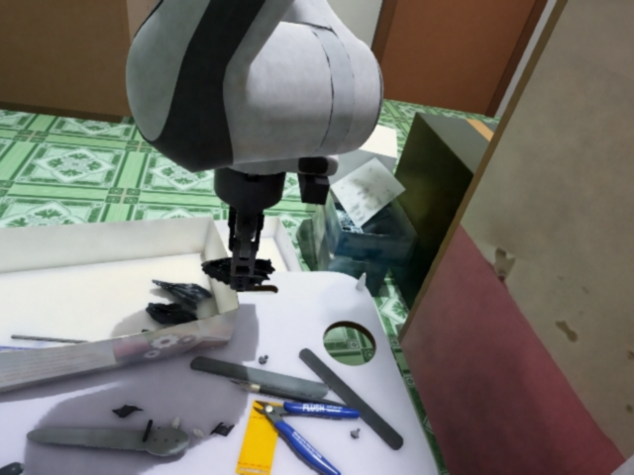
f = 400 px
farthest of the light grey sanding stick @ (308, 389) and the open blue box @ (368, 200) ... The open blue box.
the blue side cutters distance to camera ... 44.4 centimeters.
the open blue box @ (368, 200) physical width ... 20.6 centimeters.
